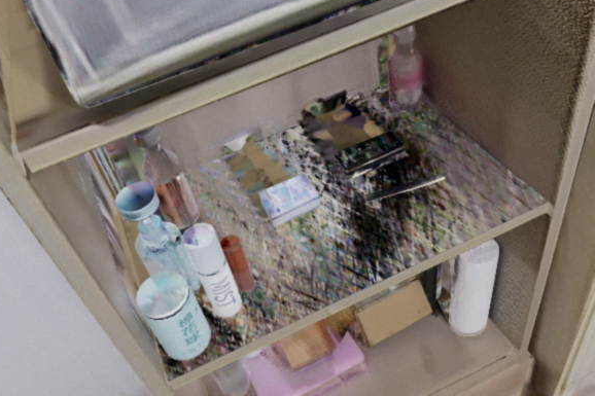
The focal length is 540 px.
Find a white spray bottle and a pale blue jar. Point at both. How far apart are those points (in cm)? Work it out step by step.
White spray bottle: at (208, 246), depth ≈ 48.7 cm
Pale blue jar: at (168, 309), depth ≈ 48.0 cm
Difference across the image ≈ 6.5 cm
Depth difference = 48.7 - 48.0 = 0.7 cm
Straight-line distance = √(difference across the image² + depth difference²) = √(6.5² + 0.7²) = 6.5 cm
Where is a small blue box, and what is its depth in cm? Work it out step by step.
Pixel: (301, 193)
Edge pixels: (265, 209), (313, 189)
Span in the image = √((313 - 265)² + (209 - 189)²) = 52 px
Physical span ≈ 6.3 cm
Depth = focal length × physical span / span in the image = 540 × 6.3 / 52 = 65.4 cm
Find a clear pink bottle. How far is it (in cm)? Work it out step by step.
Pixel: (411, 79)
Edge pixels: (388, 68), (421, 68)
Span in the image = 421 - 388 = 33 px
Physical span ≈ 4.3 cm
Depth = focal length × physical span / span in the image = 540 × 4.3 / 33 = 70.4 cm
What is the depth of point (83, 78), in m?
0.317
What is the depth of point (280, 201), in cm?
64.4
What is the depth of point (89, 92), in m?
0.323
